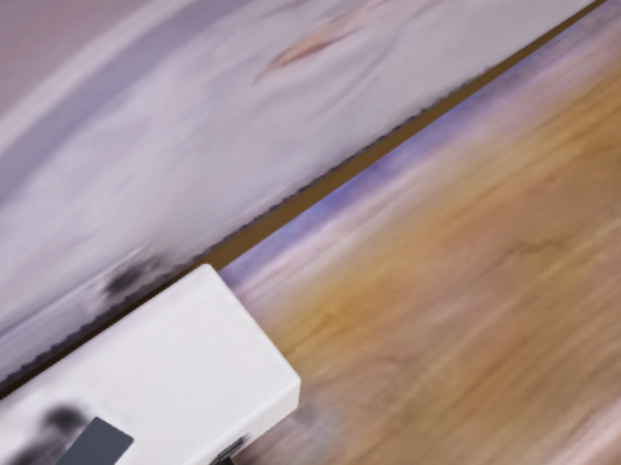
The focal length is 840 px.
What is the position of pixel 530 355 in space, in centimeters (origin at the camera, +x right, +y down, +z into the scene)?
(10.8, 6.0, 41.3)

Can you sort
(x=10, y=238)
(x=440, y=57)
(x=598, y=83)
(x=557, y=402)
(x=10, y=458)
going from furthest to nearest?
1. (x=598, y=83)
2. (x=440, y=57)
3. (x=557, y=402)
4. (x=10, y=458)
5. (x=10, y=238)

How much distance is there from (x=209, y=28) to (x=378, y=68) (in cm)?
12.9

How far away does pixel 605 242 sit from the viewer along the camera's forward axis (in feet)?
1.447

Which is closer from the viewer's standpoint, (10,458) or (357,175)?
(10,458)

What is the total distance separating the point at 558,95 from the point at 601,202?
0.069 m

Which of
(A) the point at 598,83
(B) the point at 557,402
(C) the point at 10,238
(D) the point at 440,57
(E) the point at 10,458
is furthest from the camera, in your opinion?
(A) the point at 598,83

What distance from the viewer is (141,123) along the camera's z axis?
29.8 cm

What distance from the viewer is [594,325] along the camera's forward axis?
42.1cm

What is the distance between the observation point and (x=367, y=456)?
38.8 cm

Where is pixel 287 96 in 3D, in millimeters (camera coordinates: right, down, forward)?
(-10, -58, 361)

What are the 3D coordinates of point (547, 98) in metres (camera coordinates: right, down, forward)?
(0.134, -0.076, 0.477)

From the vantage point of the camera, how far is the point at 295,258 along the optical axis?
1.399 ft

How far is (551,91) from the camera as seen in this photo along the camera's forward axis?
47.9cm

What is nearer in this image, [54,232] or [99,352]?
[54,232]

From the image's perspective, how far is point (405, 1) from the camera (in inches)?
13.77

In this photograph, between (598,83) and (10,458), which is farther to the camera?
(598,83)

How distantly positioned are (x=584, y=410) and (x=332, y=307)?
0.426ft

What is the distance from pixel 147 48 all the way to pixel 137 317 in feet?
0.450

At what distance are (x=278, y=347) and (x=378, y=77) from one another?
0.138 metres

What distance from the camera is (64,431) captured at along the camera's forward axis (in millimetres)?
339

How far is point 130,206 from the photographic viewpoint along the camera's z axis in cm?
33.9

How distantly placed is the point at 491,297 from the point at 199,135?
6.92 inches
